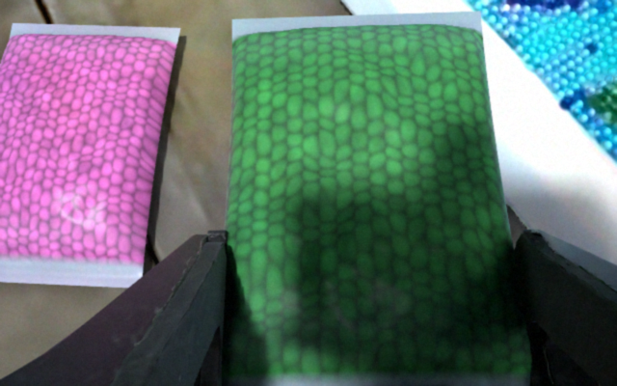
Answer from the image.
deeper of point (314, 111) and point (519, 25) = Point (519, 25).
distance between point (556, 367) and point (314, 111) = 4.9 cm.
camera depth of point (556, 367) = 7.3 cm.
point-to-point distance point (174, 64)–point (519, 25) = 9.4 cm.
farther from camera (point (313, 249) vs point (2, 78)) = Point (2, 78).
point (2, 78) → point (313, 249) length = 10.4 cm.
camera range to point (53, 47) = 14.2 cm.
